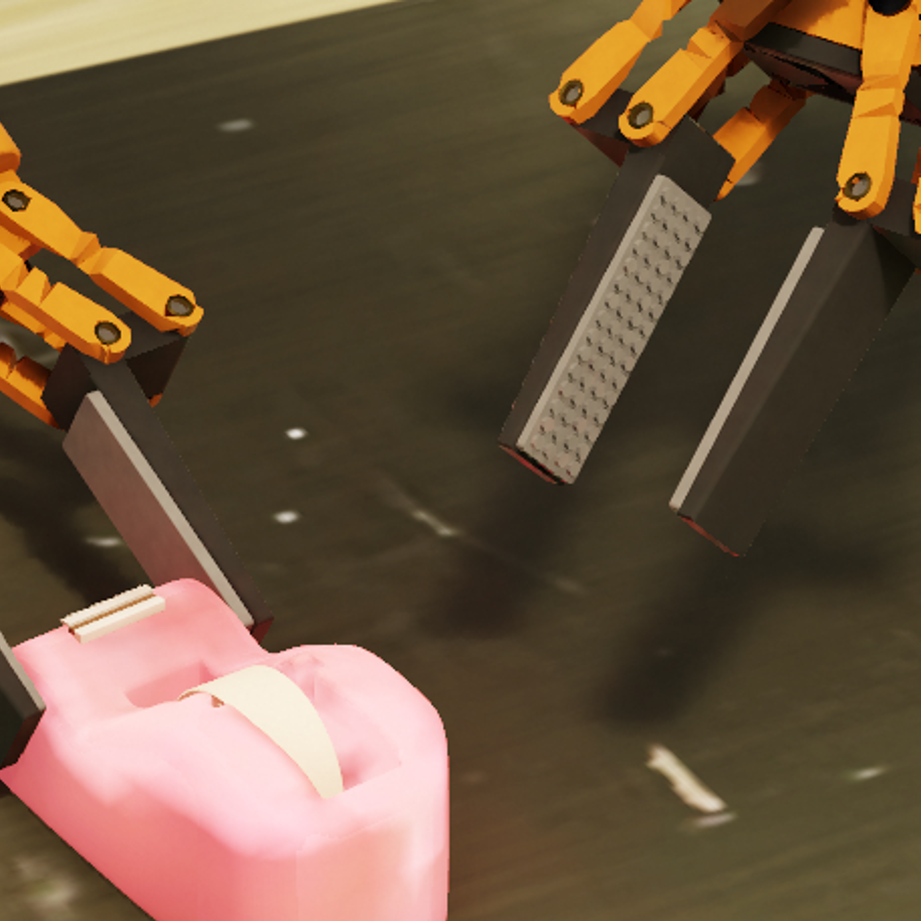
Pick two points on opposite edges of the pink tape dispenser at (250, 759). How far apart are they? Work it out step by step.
Actual span: about 6.7 cm
Opposite edges: (133, 900), (347, 644)
Span in pixels = sqrt((347 - 133)^2 + (900 - 644)^2) = 334 px
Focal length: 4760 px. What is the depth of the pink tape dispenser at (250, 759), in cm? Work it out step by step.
Distance = focal length * actual span / span in pixels = 4760 * 6.7 / 334 = 95.5 cm
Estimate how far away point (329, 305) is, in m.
1.147
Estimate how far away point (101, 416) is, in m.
1.001
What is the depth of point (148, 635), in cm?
97.3
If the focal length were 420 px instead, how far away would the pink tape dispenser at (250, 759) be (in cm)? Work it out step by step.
Distance = focal length * actual span / span in pixels = 420 * 6.7 / 334 = 8.4 cm
